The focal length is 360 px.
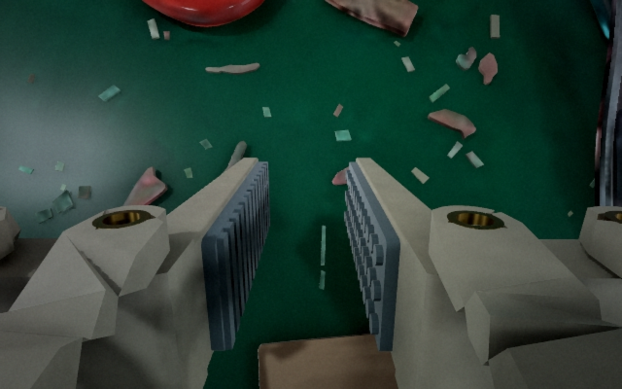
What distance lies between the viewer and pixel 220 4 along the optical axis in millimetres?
135

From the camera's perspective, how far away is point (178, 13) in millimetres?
137

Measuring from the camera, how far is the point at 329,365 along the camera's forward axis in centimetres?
11.3

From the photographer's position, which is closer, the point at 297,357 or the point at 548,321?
the point at 548,321

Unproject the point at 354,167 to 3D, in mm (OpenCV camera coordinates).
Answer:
(11, -7, 94)

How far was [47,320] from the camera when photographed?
2.5 cm

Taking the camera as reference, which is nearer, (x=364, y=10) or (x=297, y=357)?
(x=297, y=357)

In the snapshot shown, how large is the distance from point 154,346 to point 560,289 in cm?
4.0

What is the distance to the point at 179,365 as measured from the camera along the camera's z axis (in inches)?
1.67

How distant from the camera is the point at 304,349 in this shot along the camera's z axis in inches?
4.47

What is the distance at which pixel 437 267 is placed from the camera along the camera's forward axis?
0.038 metres

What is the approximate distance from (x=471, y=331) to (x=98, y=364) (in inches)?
1.57

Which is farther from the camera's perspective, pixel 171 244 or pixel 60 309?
pixel 171 244

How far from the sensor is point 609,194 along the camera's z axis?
12.2 centimetres

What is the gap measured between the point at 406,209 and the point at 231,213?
0.096 feet

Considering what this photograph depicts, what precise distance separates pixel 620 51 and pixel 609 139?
0.031m

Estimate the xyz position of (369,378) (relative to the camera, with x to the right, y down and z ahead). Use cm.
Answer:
(1.8, 5.7, 11.2)
